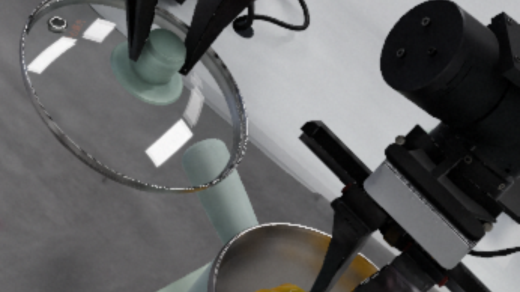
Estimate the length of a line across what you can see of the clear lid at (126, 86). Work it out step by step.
Physical size: about 15.6 cm
Edges: (39, 4), (225, 179)
Size in the image = sqrt((225 - 39)^2 + (179 - 4)^2) = 255 px
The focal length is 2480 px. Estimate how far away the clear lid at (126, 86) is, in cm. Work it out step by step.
Distance = focal length * physical size / size in the image = 2480 * 15.6 / 255 = 151.7 cm
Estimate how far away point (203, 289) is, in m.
1.542
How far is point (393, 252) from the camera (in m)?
1.846
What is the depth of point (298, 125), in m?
1.887
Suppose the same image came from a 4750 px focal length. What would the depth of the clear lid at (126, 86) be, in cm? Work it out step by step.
Distance = focal length * physical size / size in the image = 4750 * 15.6 / 255 = 290.6 cm
